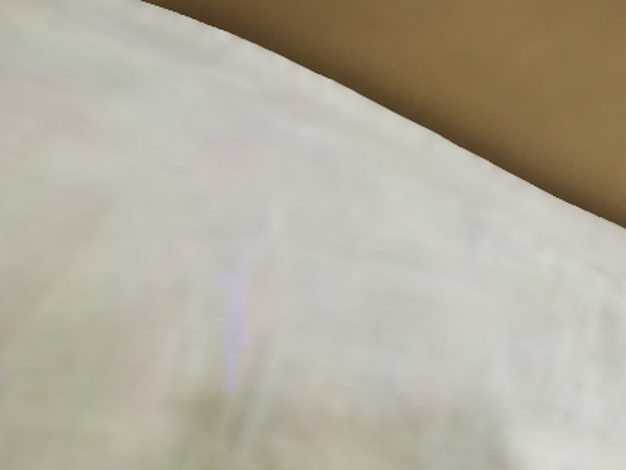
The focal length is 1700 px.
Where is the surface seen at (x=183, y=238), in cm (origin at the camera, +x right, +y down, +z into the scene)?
(-1.4, 0.0, 17.8)

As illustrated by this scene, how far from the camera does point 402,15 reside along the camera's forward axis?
0.197 meters

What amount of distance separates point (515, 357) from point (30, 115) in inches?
2.30

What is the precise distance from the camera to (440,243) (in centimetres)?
18.5

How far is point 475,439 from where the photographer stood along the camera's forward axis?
0.185 meters

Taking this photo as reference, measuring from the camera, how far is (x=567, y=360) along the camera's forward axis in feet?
0.619

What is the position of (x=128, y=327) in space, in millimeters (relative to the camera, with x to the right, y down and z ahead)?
(-19, 10, 178)

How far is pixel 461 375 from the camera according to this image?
185 millimetres

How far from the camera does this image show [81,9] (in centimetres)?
17.7

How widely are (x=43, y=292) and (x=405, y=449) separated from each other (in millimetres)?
42

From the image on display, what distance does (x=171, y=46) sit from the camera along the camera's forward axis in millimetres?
178

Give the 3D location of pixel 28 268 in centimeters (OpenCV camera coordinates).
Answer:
(-2.9, 0.3, 17.5)

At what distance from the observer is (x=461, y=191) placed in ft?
0.609

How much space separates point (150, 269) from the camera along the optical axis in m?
0.178
